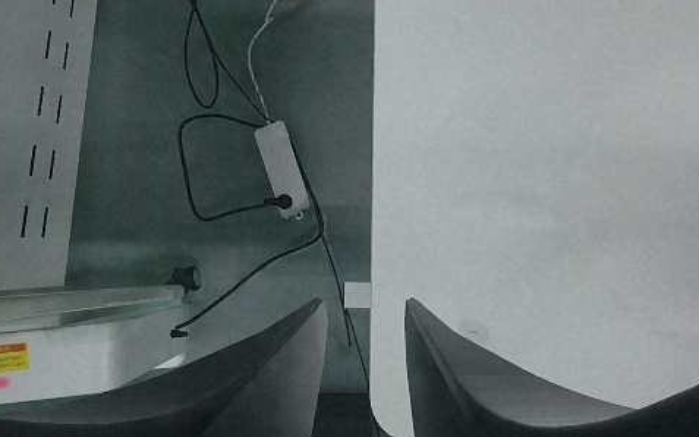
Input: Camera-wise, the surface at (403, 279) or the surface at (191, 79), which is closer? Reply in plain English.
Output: The surface at (403, 279) is closer to the camera.
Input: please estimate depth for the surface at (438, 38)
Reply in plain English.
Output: It's about 36.7 cm away.
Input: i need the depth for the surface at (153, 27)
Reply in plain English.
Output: That's 117.6 cm.
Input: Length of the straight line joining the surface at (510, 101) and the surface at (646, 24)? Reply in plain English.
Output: Somewhere around 14.9 cm.
